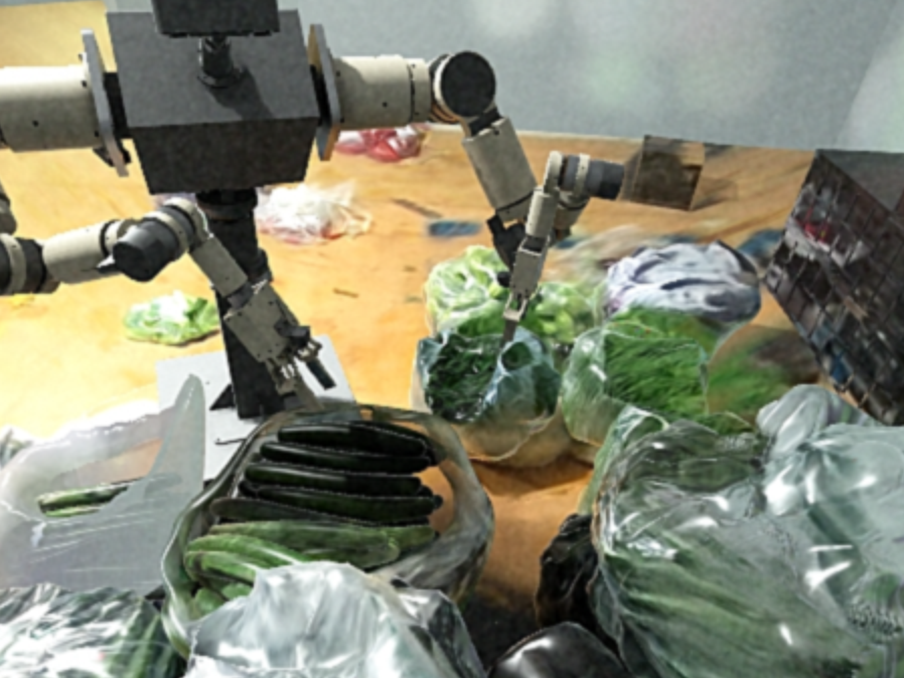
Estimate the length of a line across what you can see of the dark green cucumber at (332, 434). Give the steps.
True size ≈ 24.1 cm
Edge pixels: (278, 428), (424, 446)
Size in pixels = sqrt((424 - 278)^2 + (446 - 428)^2) = 147 px
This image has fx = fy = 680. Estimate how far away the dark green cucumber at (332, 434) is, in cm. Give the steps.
Depth = focal length * true size / size in pixels = 680 * 24.1 / 147 = 111.5 cm
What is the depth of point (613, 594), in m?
1.008
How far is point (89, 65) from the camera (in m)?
0.999
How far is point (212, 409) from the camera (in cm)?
174.5
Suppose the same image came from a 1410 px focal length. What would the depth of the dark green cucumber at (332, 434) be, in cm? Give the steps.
Depth = focal length * true size / size in pixels = 1410 * 24.1 / 147 = 231.2 cm
